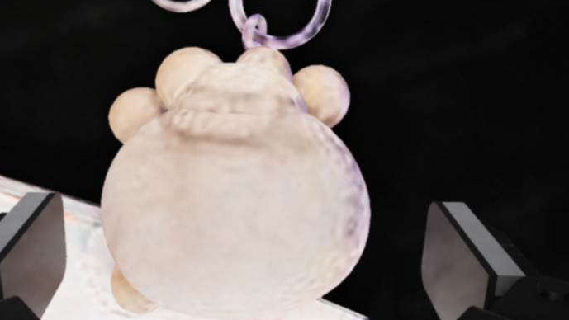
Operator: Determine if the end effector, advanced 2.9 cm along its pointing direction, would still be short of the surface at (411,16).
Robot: yes
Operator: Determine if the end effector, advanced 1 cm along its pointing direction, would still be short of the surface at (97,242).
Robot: yes
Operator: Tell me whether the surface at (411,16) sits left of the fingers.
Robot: no
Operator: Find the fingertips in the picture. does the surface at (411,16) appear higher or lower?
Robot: higher
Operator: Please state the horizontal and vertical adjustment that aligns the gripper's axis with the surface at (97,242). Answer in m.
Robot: left: 0.045 m, then down: 0.020 m
